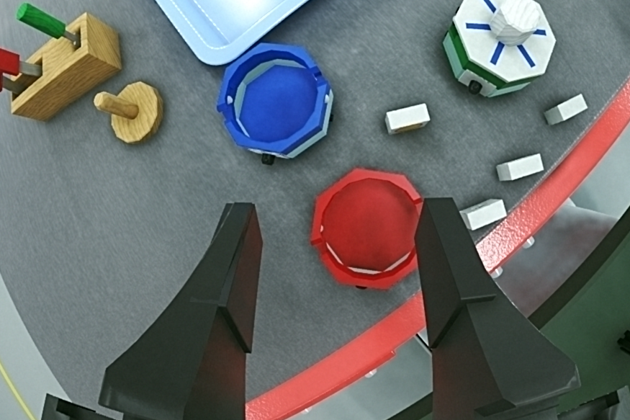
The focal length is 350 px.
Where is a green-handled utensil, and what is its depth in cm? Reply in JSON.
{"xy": [25, 9], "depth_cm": 18.4}
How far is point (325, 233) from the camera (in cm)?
25.9
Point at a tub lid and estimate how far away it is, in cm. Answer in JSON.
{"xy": [515, 27], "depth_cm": 18.7}
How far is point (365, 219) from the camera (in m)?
0.257
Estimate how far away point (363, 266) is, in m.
0.254
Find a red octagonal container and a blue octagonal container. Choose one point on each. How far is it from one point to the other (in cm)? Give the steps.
Red octagonal container: pixel (359, 238), depth ≈ 25.6 cm
Blue octagonal container: pixel (270, 92), depth ≈ 27.3 cm
Offset across the image ≈ 13.4 cm
Depth offset = 27.3 - 25.6 = 1.7 cm
Straight-line distance = sqrt(offset across the image^2 + depth offset^2) = sqrt(13.4^2 + 1.7^2) = 13.5 cm
